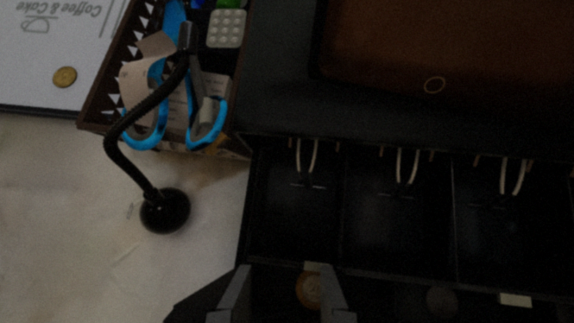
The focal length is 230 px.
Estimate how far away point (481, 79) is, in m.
0.125
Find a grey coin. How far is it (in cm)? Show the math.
Location: (438, 302)
Edges: (424, 303), (458, 303)
Size in pixels = 458 − 424 = 34 px
Actual size ≈ 2.5 cm
Distance from the camera = focal length × actual size / size in pixels = 230 × 2.5 / 34 = 16.9 cm
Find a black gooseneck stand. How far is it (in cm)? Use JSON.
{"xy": [170, 211], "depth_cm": 20.4}
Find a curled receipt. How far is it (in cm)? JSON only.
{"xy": [138, 89], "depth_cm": 17.0}
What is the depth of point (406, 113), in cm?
14.4
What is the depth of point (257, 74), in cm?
15.4
